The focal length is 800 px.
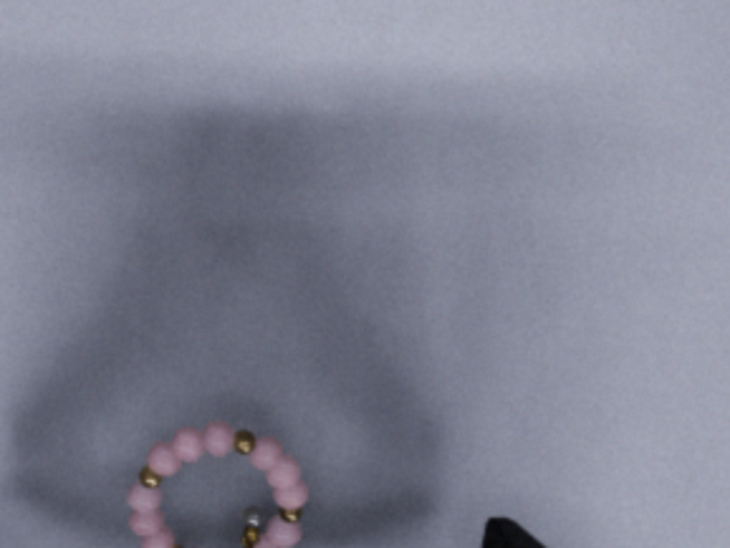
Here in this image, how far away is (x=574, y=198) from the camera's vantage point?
0.108 meters

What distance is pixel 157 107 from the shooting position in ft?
0.315

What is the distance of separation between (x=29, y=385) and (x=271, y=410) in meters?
0.035

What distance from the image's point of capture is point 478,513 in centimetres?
12.5

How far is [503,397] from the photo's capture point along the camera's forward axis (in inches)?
4.65

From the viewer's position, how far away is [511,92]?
0.102m

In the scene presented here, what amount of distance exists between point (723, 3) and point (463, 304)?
0.154ft

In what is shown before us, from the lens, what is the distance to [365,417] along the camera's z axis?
0.117 meters

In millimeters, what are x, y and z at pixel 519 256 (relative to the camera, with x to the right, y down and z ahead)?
(19, -3, 110)

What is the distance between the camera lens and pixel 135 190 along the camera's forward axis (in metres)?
0.100

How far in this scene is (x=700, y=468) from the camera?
0.126m

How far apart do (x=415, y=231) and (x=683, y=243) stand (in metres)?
0.034

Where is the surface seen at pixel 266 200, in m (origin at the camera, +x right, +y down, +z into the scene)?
(-0.013, -0.010, 0.103)

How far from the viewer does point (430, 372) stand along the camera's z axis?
11.5 cm

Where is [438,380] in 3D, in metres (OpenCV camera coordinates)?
(0.009, 0.015, 0.116)

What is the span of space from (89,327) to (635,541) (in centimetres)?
8.6

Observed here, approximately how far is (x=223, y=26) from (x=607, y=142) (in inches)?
1.96
